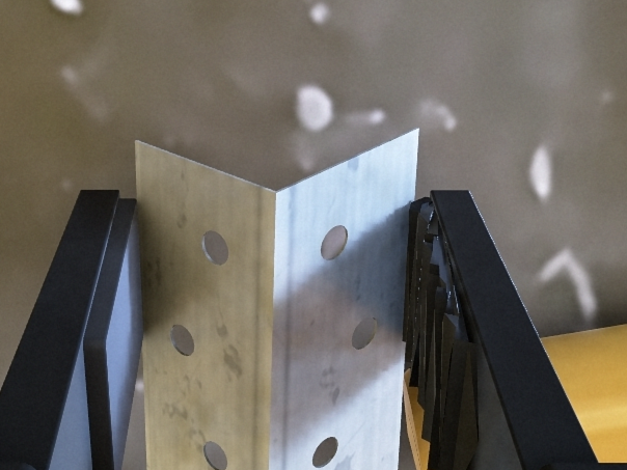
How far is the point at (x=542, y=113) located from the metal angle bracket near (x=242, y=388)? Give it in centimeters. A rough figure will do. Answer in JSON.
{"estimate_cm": 8}
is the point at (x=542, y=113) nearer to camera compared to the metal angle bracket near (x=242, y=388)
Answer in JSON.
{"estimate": false}
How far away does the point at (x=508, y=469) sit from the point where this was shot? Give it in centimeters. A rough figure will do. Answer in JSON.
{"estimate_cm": 13}
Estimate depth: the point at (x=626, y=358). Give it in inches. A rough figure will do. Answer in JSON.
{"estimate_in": 9}
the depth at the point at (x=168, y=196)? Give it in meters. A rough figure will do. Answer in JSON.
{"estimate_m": 0.18}
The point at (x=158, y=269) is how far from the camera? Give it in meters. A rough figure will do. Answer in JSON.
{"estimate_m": 0.19}
